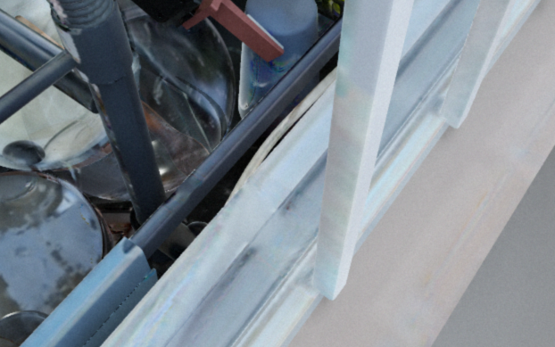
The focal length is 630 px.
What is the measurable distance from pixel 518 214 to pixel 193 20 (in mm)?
1409

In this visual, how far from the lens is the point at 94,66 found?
0.30 m

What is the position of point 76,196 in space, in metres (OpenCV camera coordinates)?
(-0.212, 0.024, 0.663)

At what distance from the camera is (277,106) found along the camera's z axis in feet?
1.37

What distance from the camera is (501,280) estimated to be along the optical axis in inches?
61.59

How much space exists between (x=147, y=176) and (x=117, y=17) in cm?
12.9

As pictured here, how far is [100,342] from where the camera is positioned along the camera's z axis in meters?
0.38

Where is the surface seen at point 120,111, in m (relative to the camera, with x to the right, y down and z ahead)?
(-0.084, -0.033, 0.334)

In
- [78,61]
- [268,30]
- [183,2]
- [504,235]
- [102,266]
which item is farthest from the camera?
[504,235]

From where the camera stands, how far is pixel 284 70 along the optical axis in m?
0.52

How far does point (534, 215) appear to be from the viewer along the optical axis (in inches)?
65.32

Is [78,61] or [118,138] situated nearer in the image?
[78,61]

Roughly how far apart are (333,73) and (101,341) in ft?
0.79

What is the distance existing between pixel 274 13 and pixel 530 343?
126.6 centimetres

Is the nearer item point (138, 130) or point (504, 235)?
point (138, 130)

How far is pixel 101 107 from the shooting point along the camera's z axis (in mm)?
333

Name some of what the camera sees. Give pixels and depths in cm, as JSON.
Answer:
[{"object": "black tube", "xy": [118, 86], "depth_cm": 31.9}]

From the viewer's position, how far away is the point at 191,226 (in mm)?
467
